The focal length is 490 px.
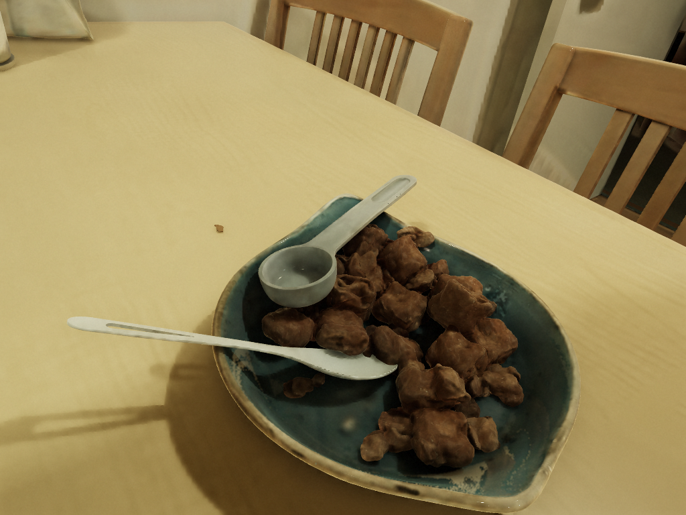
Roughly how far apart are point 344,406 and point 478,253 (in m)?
0.193

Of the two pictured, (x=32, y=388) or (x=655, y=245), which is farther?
(x=655, y=245)

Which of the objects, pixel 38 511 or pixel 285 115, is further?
pixel 285 115

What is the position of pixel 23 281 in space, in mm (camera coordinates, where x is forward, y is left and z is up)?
(293, 192, -14)

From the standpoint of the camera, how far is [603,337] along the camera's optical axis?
12.34 inches

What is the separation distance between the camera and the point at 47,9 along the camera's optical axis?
70.7cm

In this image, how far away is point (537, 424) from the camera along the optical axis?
22.3 centimetres

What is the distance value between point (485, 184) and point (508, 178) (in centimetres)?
3.7

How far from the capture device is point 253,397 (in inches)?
8.34

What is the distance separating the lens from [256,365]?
0.247 meters

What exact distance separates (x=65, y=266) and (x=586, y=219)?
425 millimetres

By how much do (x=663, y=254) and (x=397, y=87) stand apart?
23.33 inches

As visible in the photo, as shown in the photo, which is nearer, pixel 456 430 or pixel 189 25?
pixel 456 430

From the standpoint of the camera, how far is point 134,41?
0.782m

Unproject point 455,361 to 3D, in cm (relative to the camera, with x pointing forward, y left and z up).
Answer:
(24.7, -5.7, -5.2)

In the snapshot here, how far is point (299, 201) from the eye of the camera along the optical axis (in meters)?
0.414

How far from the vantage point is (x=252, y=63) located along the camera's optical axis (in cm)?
75.6
